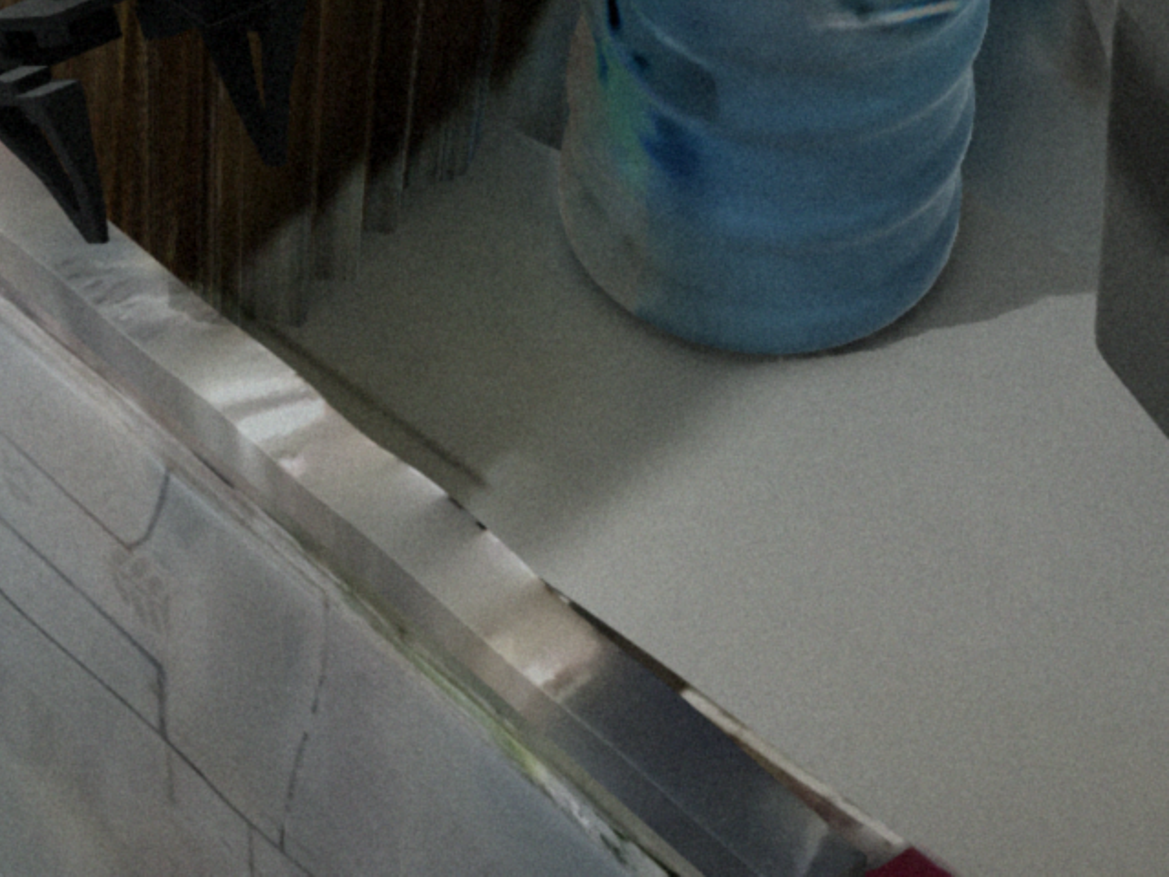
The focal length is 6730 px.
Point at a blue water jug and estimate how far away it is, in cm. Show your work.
Position in the image: (774, 187)
Opposite edges: (578, 0), (982, 41)
Size in the image = sqrt((982 - 578)**2 + (41 - 0)**2) = 406 px
Real size ~ 26.6 cm
Depth = focal length * real size / size in the image = 6730 * 26.6 / 406 = 440.9 cm
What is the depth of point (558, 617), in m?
2.687
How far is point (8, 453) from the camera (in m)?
2.941
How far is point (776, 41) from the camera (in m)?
4.305
